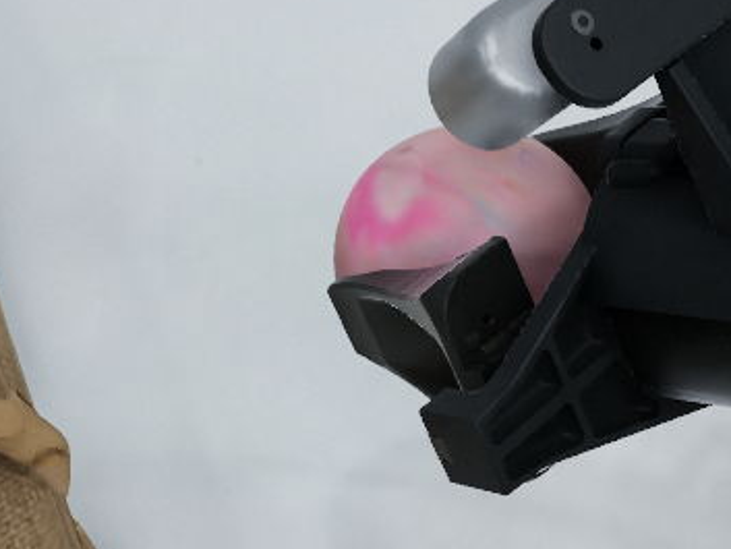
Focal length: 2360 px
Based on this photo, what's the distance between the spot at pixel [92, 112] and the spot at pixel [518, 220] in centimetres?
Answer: 27.9
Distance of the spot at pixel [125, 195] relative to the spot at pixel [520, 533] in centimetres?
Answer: 18.2
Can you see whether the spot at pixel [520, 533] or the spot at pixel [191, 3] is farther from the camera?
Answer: spot at pixel [191, 3]
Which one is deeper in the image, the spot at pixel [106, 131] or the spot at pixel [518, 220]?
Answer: spot at pixel [106, 131]
